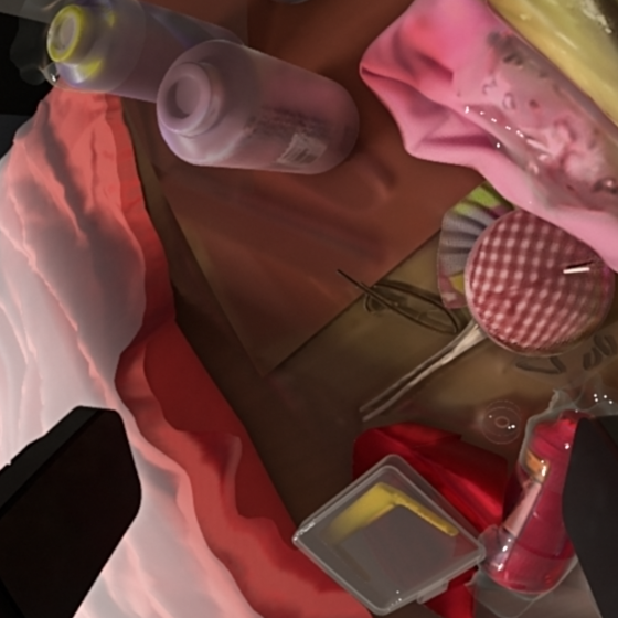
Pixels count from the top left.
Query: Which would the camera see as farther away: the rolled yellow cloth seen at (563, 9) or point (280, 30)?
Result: I'd go with point (280, 30).
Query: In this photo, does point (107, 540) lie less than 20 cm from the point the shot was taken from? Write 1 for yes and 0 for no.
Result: 1
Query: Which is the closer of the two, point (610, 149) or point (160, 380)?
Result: Point (610, 149) is closest.
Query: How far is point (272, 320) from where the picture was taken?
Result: 30 cm.
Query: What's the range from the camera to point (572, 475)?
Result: Maybe 7 cm.
